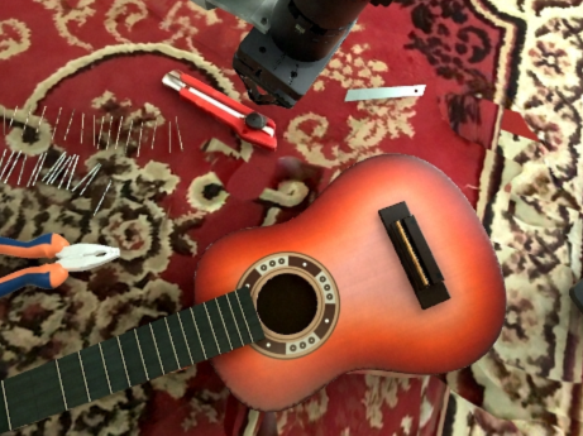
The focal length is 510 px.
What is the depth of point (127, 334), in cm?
39.0
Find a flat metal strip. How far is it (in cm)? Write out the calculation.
Pixel: (395, 91)
Endpoints: (346, 95), (424, 89)
Size in the image = √((424 - 346)² + (95 - 89)²) = 78 px
Actual size ≈ 9.6 cm
Distance from the camera = focal length · actual size / size in the image = 510 · 9.6 / 78 = 62.8 cm
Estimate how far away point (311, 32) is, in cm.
37.5
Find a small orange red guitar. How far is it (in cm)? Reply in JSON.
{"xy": [391, 234], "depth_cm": 45.5}
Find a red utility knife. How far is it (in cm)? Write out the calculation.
Pixel: (248, 132)
Endpoints: (161, 78), (275, 139)
Size in the image = √((275 - 161)² + (139 - 78)²) = 129 px
Actual size ≈ 14.4 cm
Distance from the camera = focal length · actual size / size in the image = 510 · 14.4 / 129 = 56.9 cm
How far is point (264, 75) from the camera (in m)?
0.411
